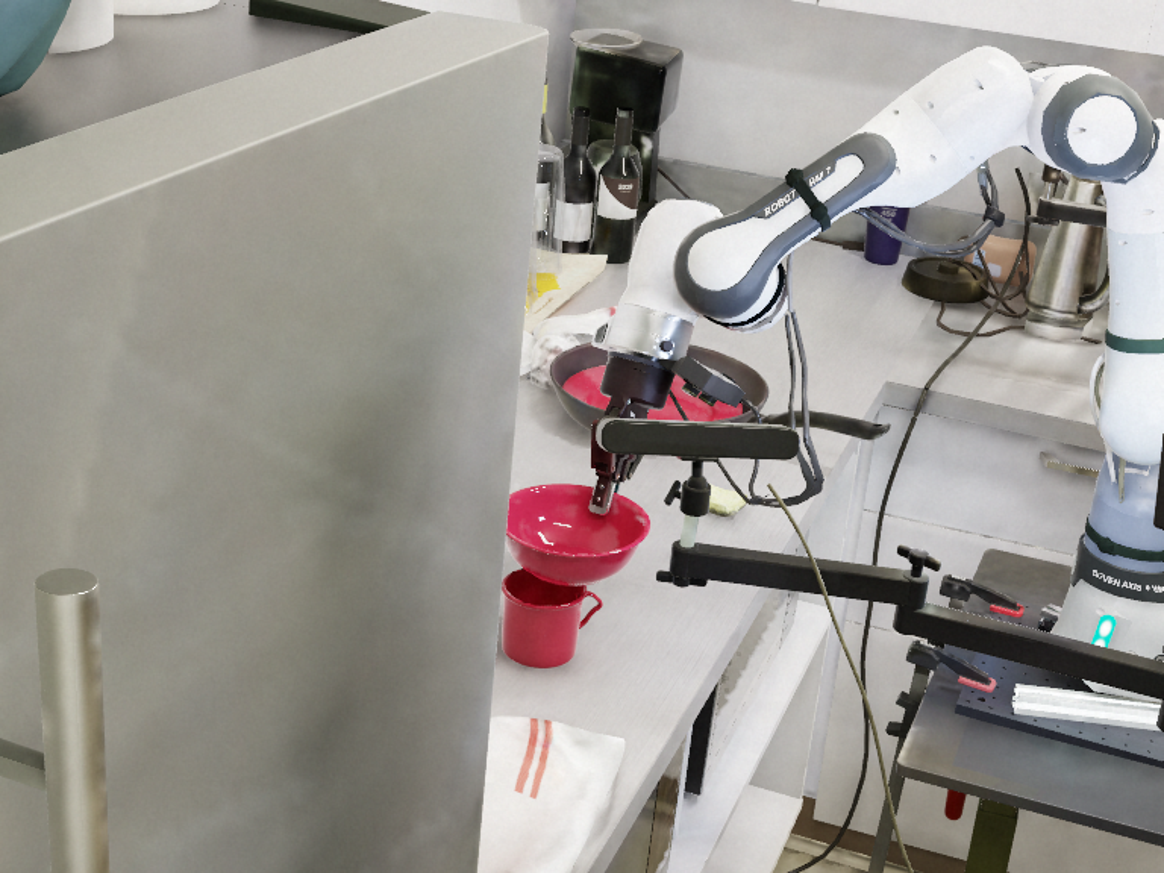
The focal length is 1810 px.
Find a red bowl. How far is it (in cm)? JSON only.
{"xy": [591, 550], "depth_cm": 197.5}
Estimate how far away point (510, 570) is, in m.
2.13
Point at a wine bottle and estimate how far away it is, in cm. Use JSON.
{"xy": [620, 188], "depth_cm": 313.9}
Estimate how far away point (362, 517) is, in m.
1.06
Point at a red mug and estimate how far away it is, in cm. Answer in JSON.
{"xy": [534, 629], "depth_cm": 191.4}
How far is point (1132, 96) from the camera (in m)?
1.82
